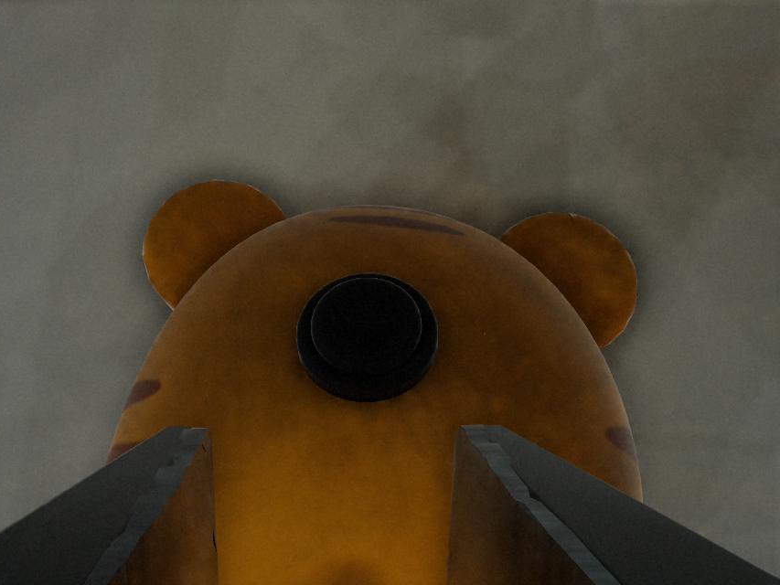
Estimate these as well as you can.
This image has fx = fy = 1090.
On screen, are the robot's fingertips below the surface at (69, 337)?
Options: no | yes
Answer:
yes
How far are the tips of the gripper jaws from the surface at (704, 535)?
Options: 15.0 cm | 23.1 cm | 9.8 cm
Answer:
9.8 cm
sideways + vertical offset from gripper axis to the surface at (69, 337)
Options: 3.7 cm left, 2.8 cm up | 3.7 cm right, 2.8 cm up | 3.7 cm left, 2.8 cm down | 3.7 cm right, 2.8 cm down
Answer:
3.7 cm left, 2.8 cm down
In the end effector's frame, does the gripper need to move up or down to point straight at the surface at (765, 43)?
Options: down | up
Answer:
up
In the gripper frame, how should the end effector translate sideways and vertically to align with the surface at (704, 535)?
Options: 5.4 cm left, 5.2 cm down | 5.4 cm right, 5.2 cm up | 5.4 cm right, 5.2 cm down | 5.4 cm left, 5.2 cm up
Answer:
5.4 cm right, 5.2 cm down
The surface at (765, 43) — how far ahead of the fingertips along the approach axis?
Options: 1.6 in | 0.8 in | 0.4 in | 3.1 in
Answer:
3.1 in
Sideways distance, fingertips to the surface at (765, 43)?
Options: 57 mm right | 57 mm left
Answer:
57 mm right
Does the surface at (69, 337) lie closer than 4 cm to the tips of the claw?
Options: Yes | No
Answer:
No
